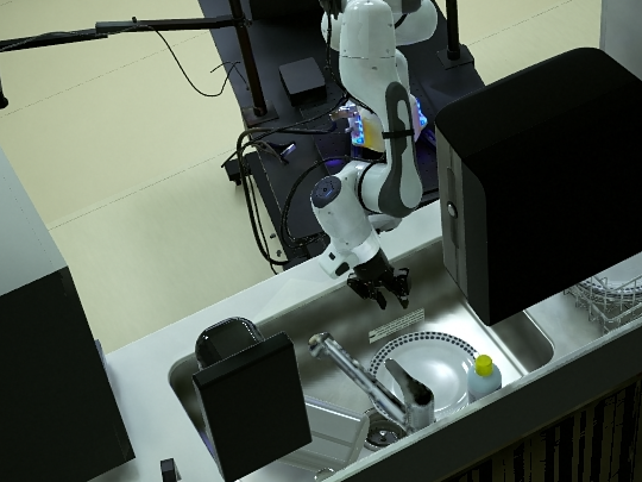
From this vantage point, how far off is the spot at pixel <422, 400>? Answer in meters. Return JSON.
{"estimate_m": 2.63}
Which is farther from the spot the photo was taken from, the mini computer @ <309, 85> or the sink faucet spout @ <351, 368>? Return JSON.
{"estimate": "mini computer"}
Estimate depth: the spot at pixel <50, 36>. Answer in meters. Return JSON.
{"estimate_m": 3.35}
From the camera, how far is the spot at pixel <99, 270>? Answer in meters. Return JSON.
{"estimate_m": 4.34}
